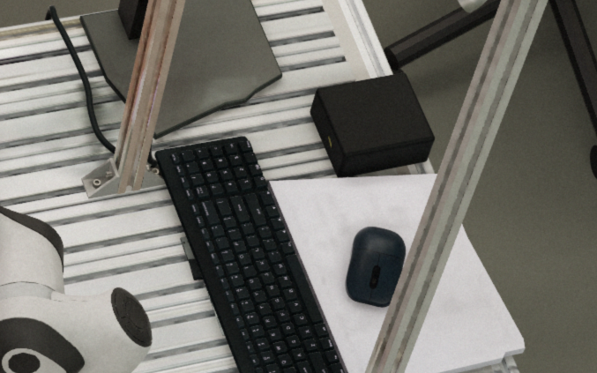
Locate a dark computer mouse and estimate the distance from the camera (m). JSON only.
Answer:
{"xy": [372, 266], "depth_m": 3.447}

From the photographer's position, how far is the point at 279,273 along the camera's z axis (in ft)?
11.320

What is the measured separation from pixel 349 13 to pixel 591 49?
0.963 m

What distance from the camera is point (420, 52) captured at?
456.9 centimetres

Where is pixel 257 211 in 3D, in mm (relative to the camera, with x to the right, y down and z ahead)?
(-48, 29, 3497)

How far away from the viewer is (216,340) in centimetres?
341.1

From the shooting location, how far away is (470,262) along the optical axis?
3.516 m

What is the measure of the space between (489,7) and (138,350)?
67.14 inches

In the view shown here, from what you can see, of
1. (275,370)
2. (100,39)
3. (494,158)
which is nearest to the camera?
(275,370)

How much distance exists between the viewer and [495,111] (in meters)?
2.850

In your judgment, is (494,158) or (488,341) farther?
(494,158)

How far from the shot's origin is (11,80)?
11.712 feet

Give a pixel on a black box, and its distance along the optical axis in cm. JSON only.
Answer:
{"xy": [369, 114], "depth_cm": 357.1}

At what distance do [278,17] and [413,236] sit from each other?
37.0 cm

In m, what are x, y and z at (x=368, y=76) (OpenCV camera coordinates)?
(0.086, -0.137, 3.671)

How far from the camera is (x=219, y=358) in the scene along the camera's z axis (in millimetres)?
3397

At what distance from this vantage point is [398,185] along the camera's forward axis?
356.3cm

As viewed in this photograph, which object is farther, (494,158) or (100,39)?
(494,158)

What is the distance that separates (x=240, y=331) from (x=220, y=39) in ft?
1.419

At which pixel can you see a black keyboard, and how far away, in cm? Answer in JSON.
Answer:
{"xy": [228, 247], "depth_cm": 345.8}
